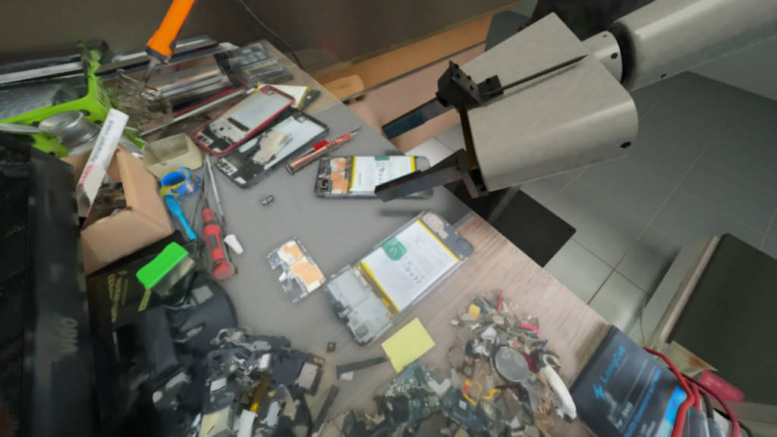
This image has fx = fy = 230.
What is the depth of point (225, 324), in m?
0.205
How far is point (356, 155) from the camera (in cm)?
32.3
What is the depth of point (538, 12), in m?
0.348
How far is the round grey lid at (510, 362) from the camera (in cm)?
20.0
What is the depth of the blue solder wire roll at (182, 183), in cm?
27.9
